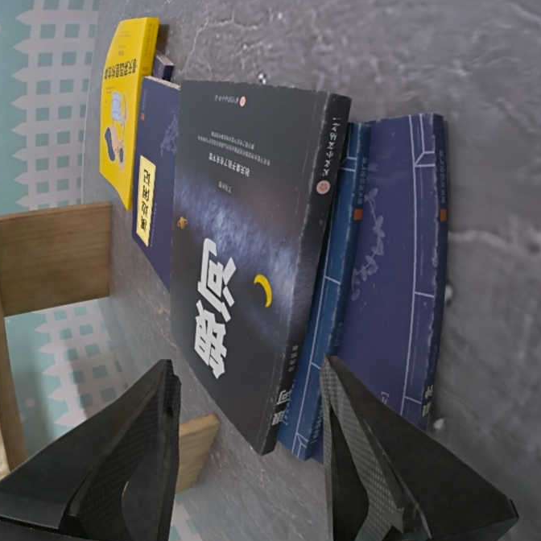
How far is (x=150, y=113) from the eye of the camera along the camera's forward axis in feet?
1.07

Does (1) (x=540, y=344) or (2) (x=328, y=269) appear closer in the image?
(1) (x=540, y=344)

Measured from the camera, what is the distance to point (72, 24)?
0.59 m

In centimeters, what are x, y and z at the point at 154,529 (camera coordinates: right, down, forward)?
(-3.1, 7.0, 8.4)

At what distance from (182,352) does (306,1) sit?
267mm

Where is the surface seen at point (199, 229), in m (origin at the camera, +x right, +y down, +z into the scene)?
(-0.046, -0.027, 0.246)

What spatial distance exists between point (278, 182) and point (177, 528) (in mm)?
603

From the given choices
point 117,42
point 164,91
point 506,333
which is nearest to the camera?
point 506,333

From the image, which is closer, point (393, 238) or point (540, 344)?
point (540, 344)

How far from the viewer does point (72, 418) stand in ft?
2.03

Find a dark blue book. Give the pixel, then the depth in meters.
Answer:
(397,272), 0.154 meters

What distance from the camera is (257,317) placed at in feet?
0.68

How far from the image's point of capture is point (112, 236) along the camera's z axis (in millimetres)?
590

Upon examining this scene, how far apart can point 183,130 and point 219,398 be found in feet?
0.61

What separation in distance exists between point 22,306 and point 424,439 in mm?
685

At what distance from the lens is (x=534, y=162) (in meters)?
0.11

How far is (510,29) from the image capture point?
0.337 feet

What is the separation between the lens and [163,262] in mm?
362
